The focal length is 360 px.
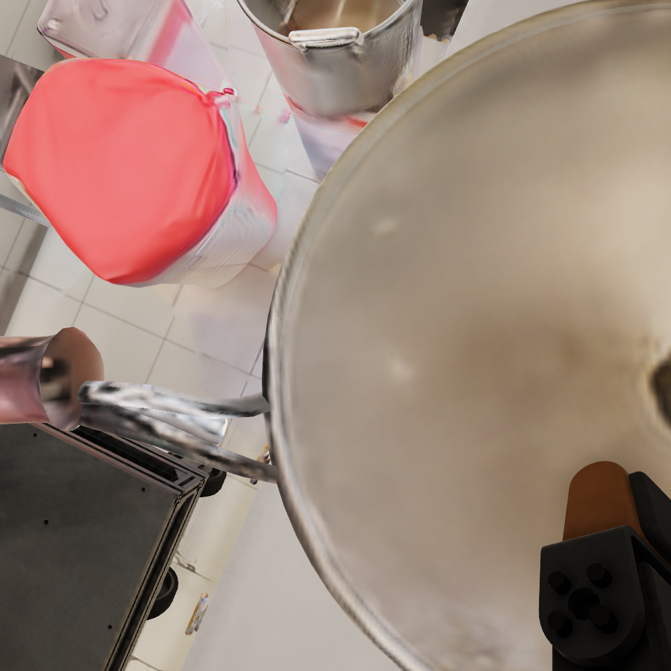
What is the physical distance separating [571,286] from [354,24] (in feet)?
2.777

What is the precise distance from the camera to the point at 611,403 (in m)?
0.105

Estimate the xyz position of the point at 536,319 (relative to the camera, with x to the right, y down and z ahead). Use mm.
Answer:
(63, -5, 111)

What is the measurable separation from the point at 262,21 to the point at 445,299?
807 mm

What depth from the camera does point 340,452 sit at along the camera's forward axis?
0.427 ft

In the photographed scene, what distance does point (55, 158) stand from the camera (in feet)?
2.363

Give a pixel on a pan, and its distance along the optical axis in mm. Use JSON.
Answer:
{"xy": [14, 389], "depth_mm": 108}

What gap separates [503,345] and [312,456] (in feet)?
0.256

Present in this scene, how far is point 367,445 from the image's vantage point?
0.126 m

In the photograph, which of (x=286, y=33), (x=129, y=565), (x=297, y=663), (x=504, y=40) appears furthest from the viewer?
(x=286, y=33)

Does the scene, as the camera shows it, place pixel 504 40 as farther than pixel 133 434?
Yes

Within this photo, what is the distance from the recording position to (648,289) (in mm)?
106

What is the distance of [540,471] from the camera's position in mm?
109

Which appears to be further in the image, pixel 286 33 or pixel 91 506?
pixel 286 33

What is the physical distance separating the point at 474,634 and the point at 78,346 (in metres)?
0.164

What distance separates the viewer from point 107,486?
68.4cm

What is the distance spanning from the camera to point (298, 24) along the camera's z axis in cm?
73.8

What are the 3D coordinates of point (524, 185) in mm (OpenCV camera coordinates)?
(63, -49, 119)
